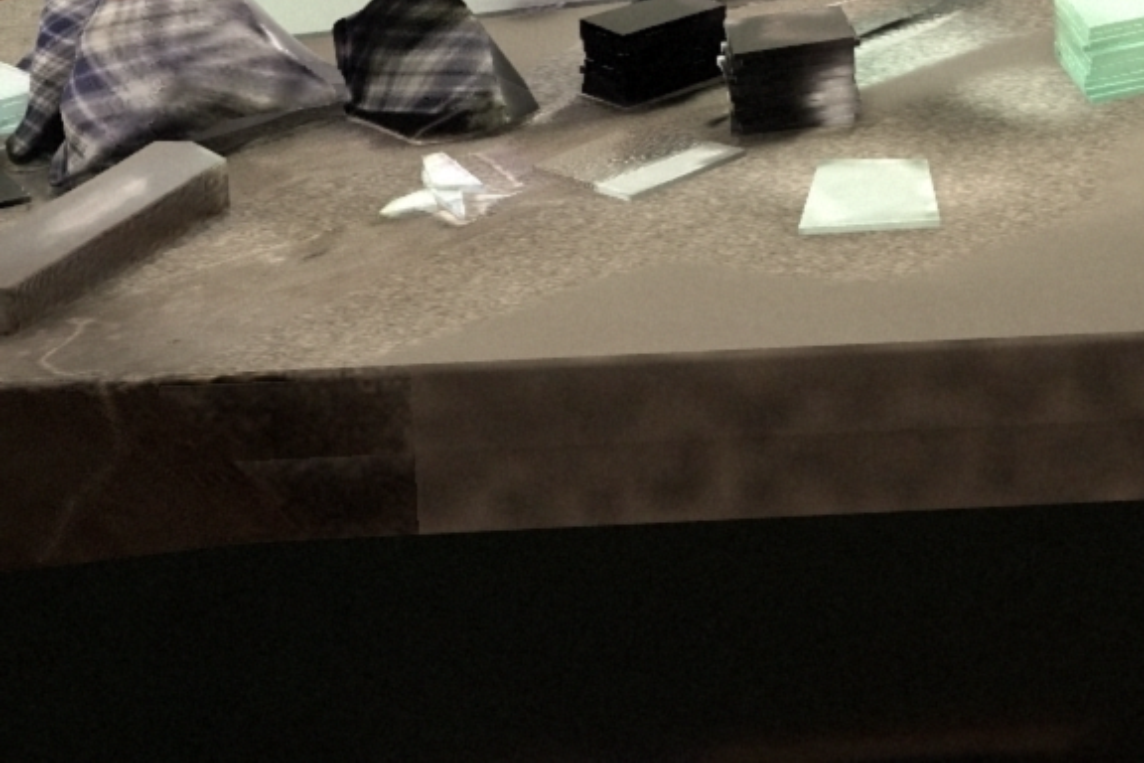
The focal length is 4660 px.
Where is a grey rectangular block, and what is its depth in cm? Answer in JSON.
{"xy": [48, 251], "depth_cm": 229.3}
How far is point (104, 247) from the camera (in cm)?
231.5
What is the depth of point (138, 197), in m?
2.353
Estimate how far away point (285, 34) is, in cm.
251.6
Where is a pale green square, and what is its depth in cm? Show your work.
Position in the image: (878, 195)
Edges: (808, 196), (935, 196)
Size in pixels = 935 − 808 = 127 px
Physical size ≈ 6.5 cm
Distance = focal length × physical size / size in pixels = 4660 × 6.5 / 127 = 238.5 cm
